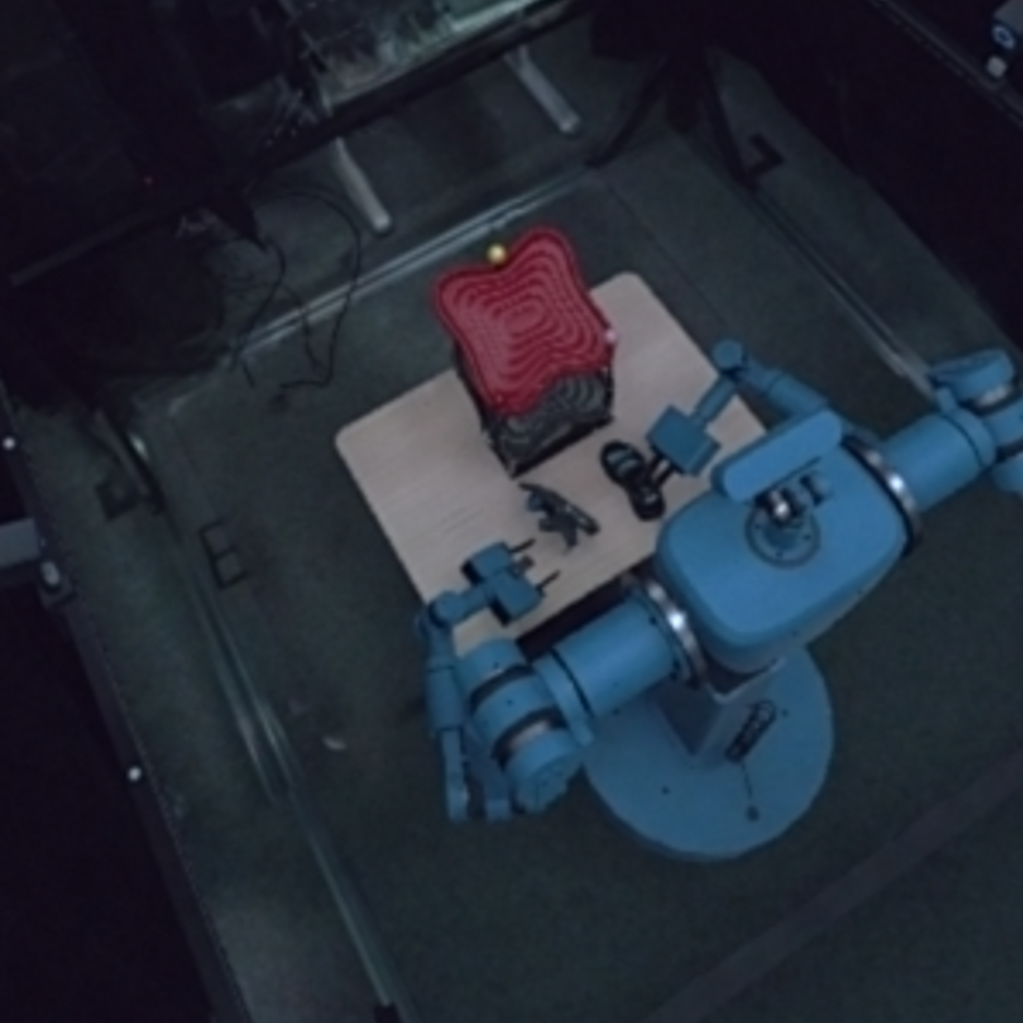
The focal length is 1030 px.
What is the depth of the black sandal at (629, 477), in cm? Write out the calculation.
Actual span ≈ 19.3 cm
Endpoints: (611, 439), (651, 521)
Apparent span = √((651 - 611)² + (521 - 439)²) = 91 px
Depth = focal length · actual span / apparent span = 1030 · 19.3 / 91 = 218.5 cm
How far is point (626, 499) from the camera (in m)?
2.158
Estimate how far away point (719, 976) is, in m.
2.224
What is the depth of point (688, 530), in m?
1.289
